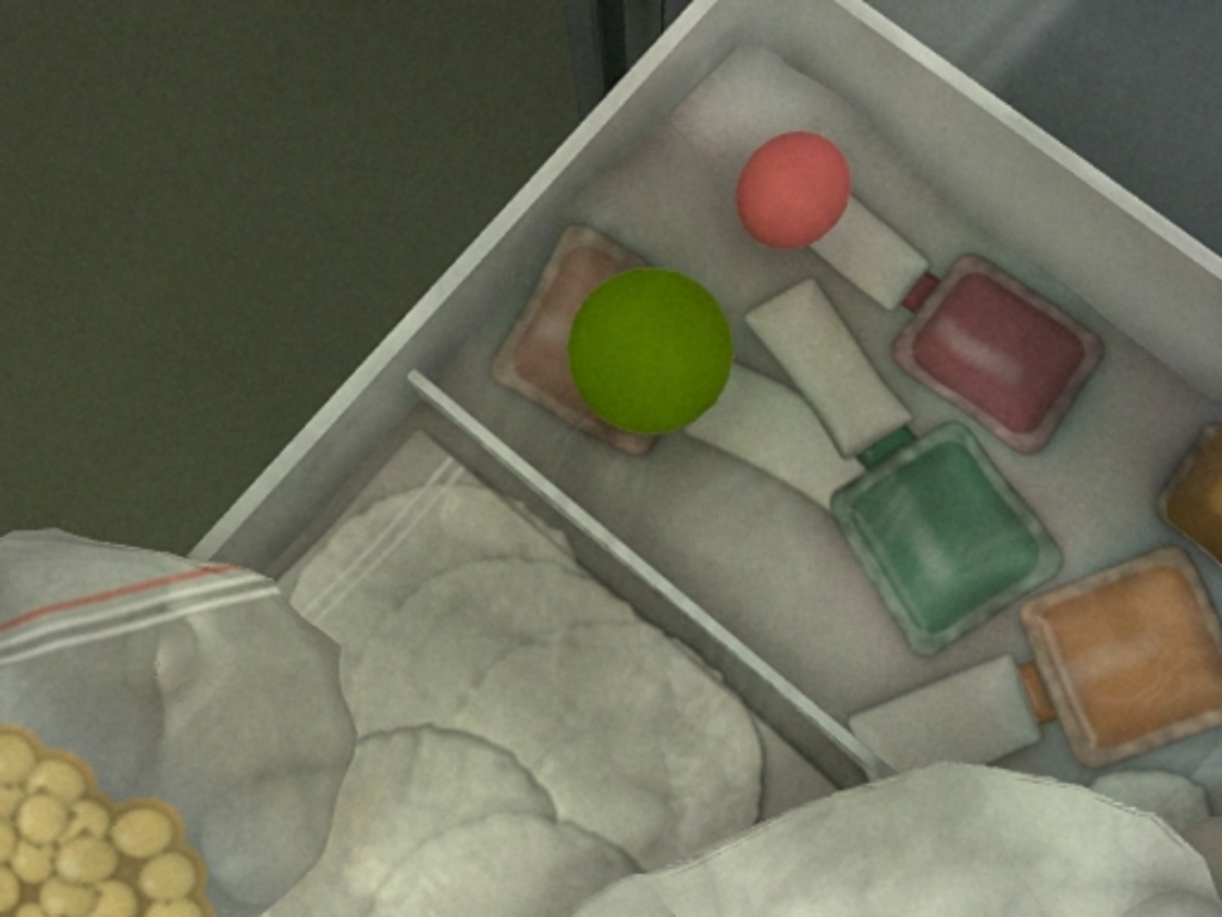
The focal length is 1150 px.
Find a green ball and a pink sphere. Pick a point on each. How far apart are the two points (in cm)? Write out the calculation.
Green ball: pixel (628, 359), depth ≈ 16.6 cm
Pink sphere: pixel (805, 189), depth ≈ 17.9 cm
Difference across the image ≈ 3.9 cm
Depth difference = 17.9 - 16.6 = 1.3 cm
Total distance = √(difference across the image² + depth difference²) = √(3.9² + 1.3²) = 4.1 cm
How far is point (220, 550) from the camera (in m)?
0.178
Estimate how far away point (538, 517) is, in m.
0.193
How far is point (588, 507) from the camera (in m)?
0.191
